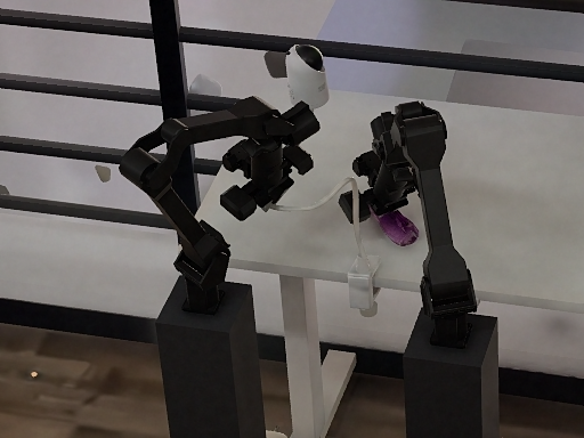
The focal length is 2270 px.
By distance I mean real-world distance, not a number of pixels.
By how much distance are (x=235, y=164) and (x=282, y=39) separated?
91.8 cm

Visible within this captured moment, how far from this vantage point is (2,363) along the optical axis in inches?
212.76

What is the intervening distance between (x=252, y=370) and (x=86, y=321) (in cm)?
127.2

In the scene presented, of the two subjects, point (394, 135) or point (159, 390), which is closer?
point (394, 135)

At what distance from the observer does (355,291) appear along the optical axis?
170.42 inches

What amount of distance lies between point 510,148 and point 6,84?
1.28m

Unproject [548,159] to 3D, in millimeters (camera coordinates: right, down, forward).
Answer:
(517, -121, 4590)

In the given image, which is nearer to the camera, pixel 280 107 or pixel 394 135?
pixel 394 135

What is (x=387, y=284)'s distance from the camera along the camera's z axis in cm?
432.0

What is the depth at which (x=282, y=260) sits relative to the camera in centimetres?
438.0

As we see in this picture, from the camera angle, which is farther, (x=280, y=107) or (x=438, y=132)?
(x=280, y=107)

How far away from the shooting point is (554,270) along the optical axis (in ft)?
14.11

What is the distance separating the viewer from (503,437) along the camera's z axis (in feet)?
16.70

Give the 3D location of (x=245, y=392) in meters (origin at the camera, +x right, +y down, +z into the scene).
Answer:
(-0.086, 0.323, 4.218)

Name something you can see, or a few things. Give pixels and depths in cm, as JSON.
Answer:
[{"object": "dark metal railing", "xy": [164, 42], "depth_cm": 504.0}]

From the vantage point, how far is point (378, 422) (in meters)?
5.15

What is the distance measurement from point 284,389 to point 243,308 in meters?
1.15

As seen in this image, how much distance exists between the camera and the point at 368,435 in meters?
5.12
